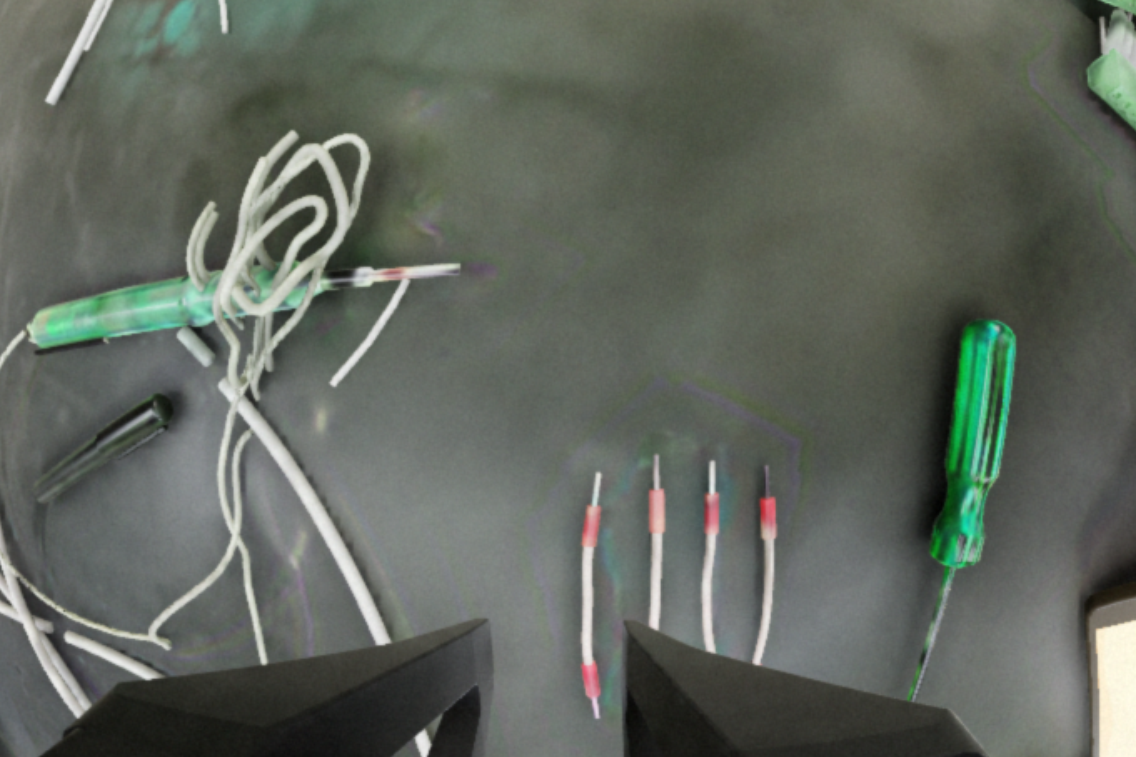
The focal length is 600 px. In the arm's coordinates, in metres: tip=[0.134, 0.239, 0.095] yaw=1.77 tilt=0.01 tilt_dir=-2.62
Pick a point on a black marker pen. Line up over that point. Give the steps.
Black marker pen: pixel (150, 422)
Going straight down, the gripper lands at: (566, 561)
Error right in the picture ≈ -0.116 m
Error up in the picture ≈ 0.040 m
Picture right, in the arm's axes = (cos(yaw), sin(yaw)) = (cos(1.77), sin(1.77)) = (-0.198, 0.980)
Picture up, in the arm's axes = (-sin(yaw), cos(yaw)) = (-0.980, -0.198)
Move = error right · picture right + error up · picture up = -0.116 · (-0.198, 0.980) + 0.040 · (-0.980, -0.198) = (-0.016, -0.122) m
Goal = tip + move = (0.134, 0.239) + (-0.016, -0.122) = (0.118, 0.117) m
Distance to move = √((-0.016)² + (-0.122)²) = 0.123 m
Lined up before moving (within 0.02 m)? 0.123 ≥ 0.02, so no
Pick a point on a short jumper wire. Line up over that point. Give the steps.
Short jumper wire: pixel (593, 511)
Going straight down, the gripper lands at: (566, 561)
Error right in the picture ≈ 0.007 m
Error up in the picture ≈ 0.015 m
Picture right, in the arm's axes = (cos(yaw), sin(yaw)) = (cos(1.77), sin(1.77)) = (-0.198, 0.980)
Picture up, in the arm's axes = (-sin(yaw), cos(yaw)) = (-0.980, -0.198)
Move = error right · picture right + error up · picture up = 0.007 · (-0.198, 0.980) + 0.015 · (-0.980, -0.198) = (-0.016, 0.004) m
Goal = tip + move = (0.134, 0.239) + (-0.016, 0.004) = (0.118, 0.243) m
Distance to move = √((-0.016)² + 0.004²) = 0.016 m
Lined up before moving (within 0.02 m)? 0.016 < 0.02, so yes
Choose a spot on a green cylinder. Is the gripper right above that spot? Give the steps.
Green cylinder: pixel (110, 310)
Going straight down, the gripper lands at: (566, 561)
Error right in the picture ≈ -0.126 m
Error up in the picture ≈ 0.071 m
Picture right, in the arm's axes = (cos(yaw), sin(yaw)) = (cos(1.77), sin(1.77)) = (-0.198, 0.980)
Picture up, in the arm's axes = (-sin(yaw), cos(yaw)) = (-0.980, -0.198)
Move = error right · picture right + error up · picture up = -0.126 · (-0.198, 0.980) + 0.071 · (-0.980, -0.198) = (-0.045, -0.138) m
Goal = tip + move = (0.134, 0.239) + (-0.045, -0.138) = (0.089, 0.101) m
Distance to move = √((-0.045)² + (-0.138)²) = 0.145 m
Lined up (within 0.02 m)? 0.145 ≥ 0.02, so no
